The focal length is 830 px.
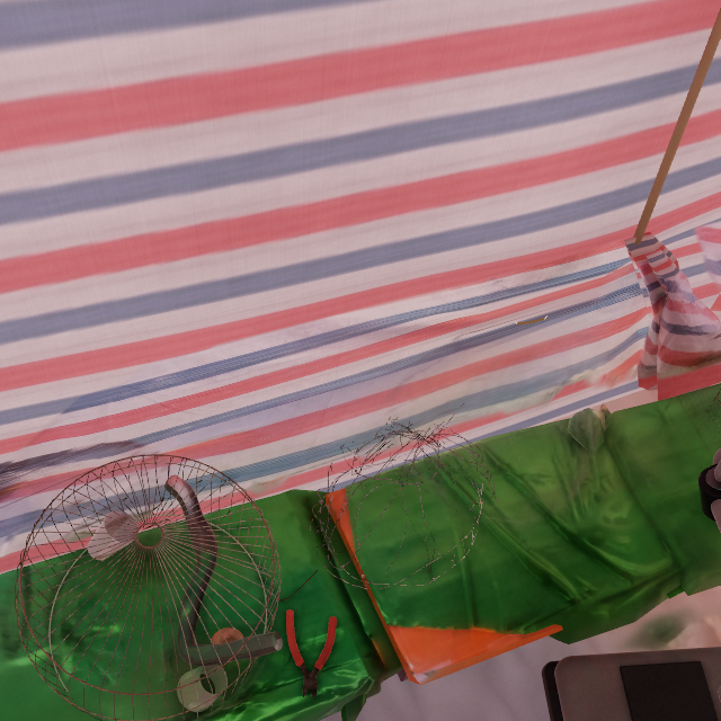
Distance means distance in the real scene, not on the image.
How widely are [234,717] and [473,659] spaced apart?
1.647ft

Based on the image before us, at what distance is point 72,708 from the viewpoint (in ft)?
5.415

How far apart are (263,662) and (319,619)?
149 mm

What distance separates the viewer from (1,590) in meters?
1.767

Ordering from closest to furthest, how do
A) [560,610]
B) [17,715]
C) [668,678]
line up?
[17,715]
[560,610]
[668,678]

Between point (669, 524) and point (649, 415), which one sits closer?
point (669, 524)

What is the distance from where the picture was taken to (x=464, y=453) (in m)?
1.981

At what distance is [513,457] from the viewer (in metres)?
1.984

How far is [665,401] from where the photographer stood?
2.047 m

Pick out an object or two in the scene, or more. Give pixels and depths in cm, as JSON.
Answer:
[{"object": "red handled pliers", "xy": [308, 679], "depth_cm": 170.5}]

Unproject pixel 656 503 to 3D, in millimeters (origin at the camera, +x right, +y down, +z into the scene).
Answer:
(678, 327, 1895)

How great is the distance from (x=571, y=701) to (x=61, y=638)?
113.2cm

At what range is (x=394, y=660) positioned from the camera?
5.744ft

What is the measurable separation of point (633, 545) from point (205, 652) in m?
0.973

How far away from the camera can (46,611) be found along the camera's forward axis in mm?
1751

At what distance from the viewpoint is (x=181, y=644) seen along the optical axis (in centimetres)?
166.4

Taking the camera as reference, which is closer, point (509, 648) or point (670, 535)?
point (509, 648)

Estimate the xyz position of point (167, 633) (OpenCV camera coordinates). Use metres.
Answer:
(-0.408, 0.576, 1.745)
